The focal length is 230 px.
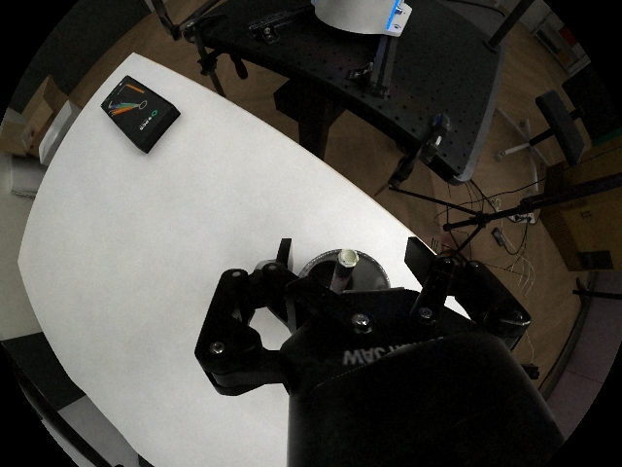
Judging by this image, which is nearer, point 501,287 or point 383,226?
point 501,287

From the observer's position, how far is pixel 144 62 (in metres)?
0.348

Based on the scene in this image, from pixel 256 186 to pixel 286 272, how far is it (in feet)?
0.769

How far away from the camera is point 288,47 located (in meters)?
0.299

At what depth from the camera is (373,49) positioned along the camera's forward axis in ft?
0.993

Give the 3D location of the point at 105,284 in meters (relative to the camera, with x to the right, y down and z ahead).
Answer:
(-0.385, 0.096, 0.293)

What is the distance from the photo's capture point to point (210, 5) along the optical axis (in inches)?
12.25

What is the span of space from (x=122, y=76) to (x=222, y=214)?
0.533m

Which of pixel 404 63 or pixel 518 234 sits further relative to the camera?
pixel 518 234

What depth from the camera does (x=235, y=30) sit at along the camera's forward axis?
0.305 meters

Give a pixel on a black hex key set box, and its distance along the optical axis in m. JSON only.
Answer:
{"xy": [123, 101], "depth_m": 0.299}

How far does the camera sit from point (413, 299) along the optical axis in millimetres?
91

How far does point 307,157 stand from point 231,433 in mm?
486

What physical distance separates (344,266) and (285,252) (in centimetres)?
5.3

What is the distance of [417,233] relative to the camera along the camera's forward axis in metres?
1.049

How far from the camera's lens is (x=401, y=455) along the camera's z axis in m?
0.021

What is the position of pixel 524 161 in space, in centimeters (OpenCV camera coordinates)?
(162.6, -54.4, 111.9)

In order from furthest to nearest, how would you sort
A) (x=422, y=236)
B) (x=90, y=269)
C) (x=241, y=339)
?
(x=422, y=236), (x=90, y=269), (x=241, y=339)
